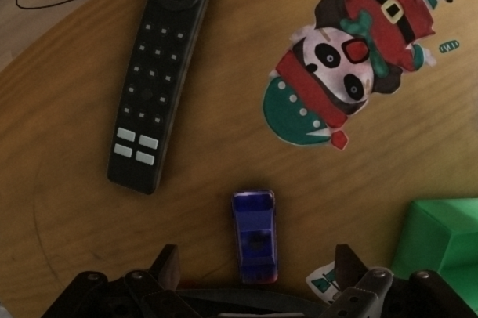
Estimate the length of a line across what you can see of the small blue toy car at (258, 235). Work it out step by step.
Physical size: about 2.5 cm
Edge pixels: (235, 237), (275, 235)
Size in pixels = sqrt((275 - 235)^2 + (237 - 235)^2) = 40 px
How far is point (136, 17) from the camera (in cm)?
16.0
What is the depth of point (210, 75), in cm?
16.9
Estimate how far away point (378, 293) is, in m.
0.090
